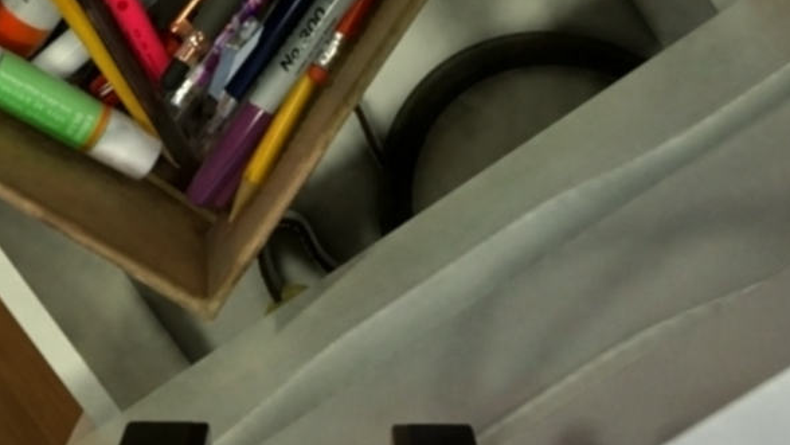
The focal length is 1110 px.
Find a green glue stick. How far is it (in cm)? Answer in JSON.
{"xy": [102, 137], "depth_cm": 41.3}
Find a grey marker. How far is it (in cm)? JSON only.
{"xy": [250, 120], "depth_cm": 40.9}
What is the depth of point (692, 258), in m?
0.268
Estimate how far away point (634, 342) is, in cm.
25.0
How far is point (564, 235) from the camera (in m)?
0.351
